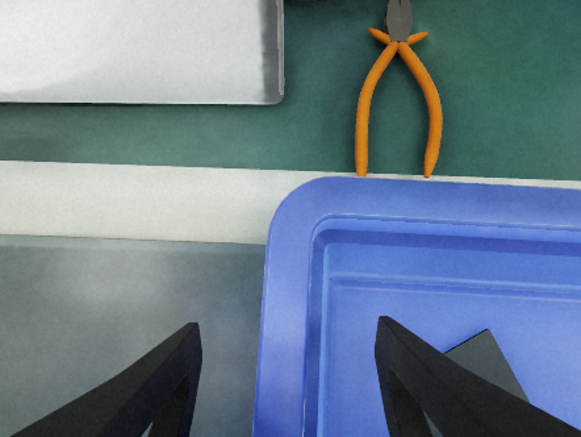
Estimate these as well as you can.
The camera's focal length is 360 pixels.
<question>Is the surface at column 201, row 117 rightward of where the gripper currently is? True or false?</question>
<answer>false</answer>
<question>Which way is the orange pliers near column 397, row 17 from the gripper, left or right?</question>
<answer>right</answer>
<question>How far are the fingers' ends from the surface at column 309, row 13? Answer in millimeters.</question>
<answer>approximately 175 mm</answer>
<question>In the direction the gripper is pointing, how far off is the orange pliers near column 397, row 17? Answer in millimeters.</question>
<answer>approximately 131 mm</answer>
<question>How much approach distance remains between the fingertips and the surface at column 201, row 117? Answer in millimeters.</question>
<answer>approximately 107 mm</answer>
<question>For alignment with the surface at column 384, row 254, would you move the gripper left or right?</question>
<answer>right</answer>
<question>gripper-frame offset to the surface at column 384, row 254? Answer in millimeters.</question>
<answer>right 33 mm / up 13 mm / forward 25 mm</answer>
